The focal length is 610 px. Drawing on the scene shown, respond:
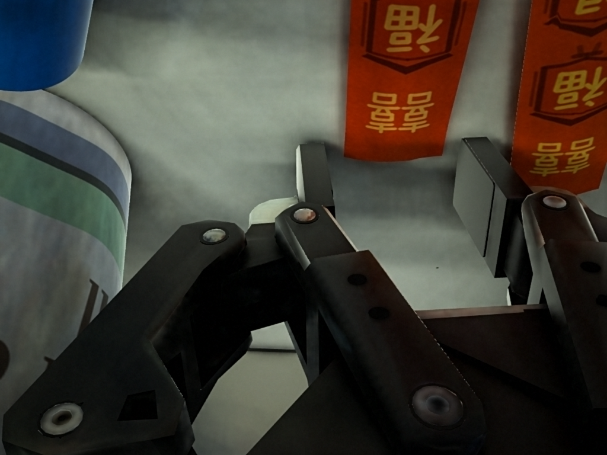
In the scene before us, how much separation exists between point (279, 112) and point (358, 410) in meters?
0.094

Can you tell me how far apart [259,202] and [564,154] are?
8.8 centimetres

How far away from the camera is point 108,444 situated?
0.248 ft

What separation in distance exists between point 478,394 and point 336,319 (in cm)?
2.2

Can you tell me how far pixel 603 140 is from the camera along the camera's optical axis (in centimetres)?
15.9

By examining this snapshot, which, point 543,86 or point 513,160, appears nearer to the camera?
point 543,86

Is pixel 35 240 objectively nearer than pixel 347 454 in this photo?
No

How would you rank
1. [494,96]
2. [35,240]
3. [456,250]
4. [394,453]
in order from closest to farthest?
[394,453] < [35,240] < [494,96] < [456,250]

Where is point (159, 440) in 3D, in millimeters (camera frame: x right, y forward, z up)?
(-18, 77, -27)

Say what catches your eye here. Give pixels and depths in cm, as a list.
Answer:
- red paper strip (398, 56): 13.6 cm

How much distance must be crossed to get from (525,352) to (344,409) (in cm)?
2.9

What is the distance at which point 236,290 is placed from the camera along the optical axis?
11.8 centimetres

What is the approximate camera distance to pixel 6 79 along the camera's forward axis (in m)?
0.113

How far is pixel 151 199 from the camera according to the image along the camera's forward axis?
0.190m

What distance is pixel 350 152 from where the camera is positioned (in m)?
0.165

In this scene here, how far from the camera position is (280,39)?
14.0 centimetres

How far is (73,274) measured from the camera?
0.437 ft

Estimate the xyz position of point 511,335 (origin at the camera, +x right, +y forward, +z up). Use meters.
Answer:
(0.033, 0.096, -0.017)
